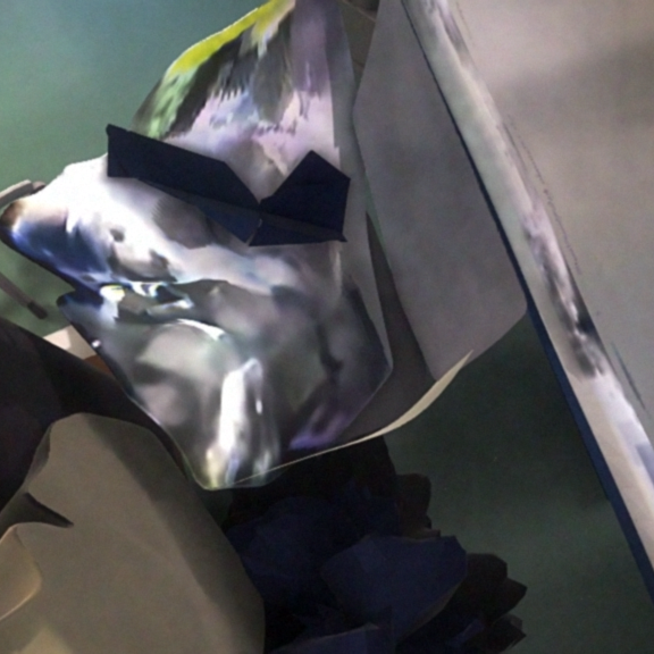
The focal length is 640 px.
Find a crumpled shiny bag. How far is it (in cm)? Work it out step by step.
Pixel: (345, 365)
Edges: (163, 74), (430, 403)
Apparent size = sqrt((430 - 163)**2 + (403 - 74)**2) = 424 px
Actual size ~ 42.9 cm
Distance from the camera = focal length * actual size / apparent size = 640 * 42.9 / 424 = 64.8 cm
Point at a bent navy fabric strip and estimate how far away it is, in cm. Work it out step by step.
Pixel: (187, 175)
Edges: (106, 175), (346, 206)
Apparent size = sqrt((346 - 106)**2 + (206 - 175)**2) = 242 px
Actual size ~ 24.5 cm
Distance from the camera = focal length * actual size / apparent size = 640 * 24.5 / 242 = 64.8 cm
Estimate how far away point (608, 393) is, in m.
0.410
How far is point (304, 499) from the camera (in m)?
0.783
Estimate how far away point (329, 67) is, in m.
0.645
